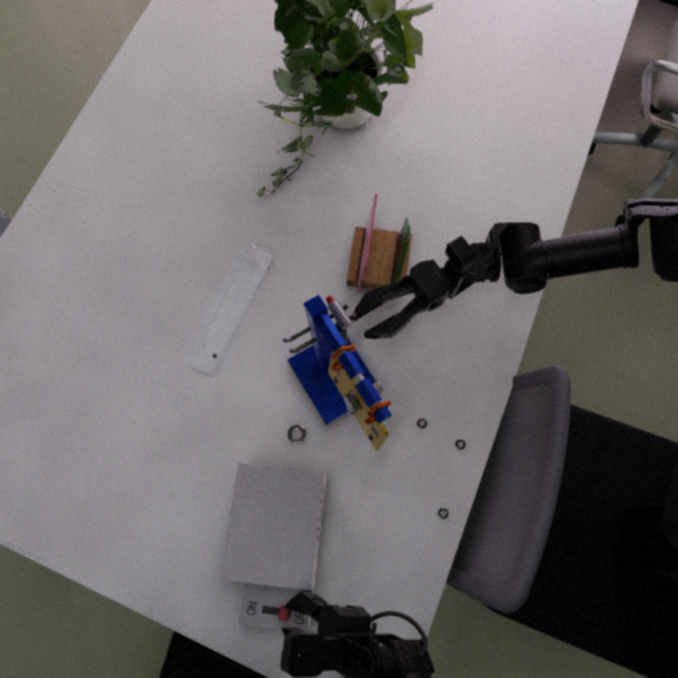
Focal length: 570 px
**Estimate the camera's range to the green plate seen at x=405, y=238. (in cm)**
112.0

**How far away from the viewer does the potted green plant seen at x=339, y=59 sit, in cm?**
109.7

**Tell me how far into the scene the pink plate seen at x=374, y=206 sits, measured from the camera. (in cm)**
112.8

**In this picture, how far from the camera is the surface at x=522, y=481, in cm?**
100.4

